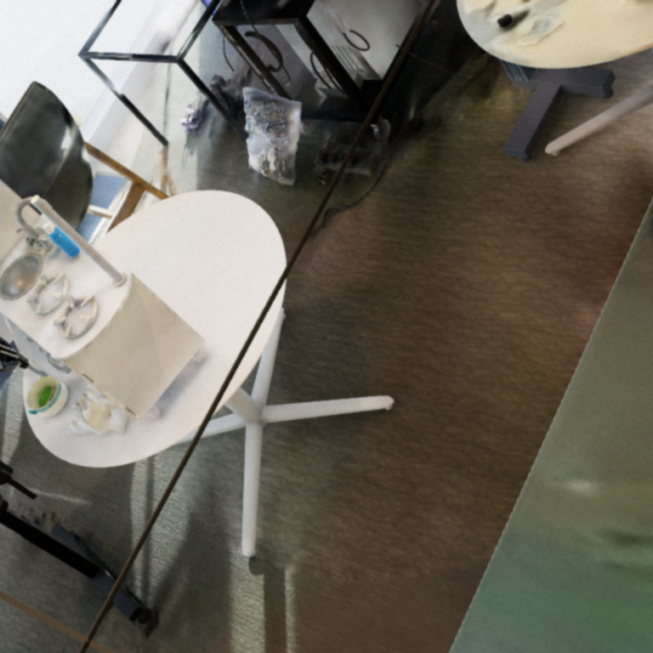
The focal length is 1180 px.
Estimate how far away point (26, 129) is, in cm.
446.0
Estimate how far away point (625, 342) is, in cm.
299.5
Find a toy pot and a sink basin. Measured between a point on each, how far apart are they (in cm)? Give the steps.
Toy pot: pixel (53, 406), depth ~ 366.8 cm
Sink basin: pixel (14, 288), depth ~ 344.7 cm
Offset across the image ~ 36.9 cm
Depth offset = 366.8 - 344.7 = 22.1 cm
Total distance = sqrt(offset across the image**2 + depth offset**2) = sqrt(36.9**2 + 22.1**2) = 43.0 cm
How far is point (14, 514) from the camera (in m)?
3.864
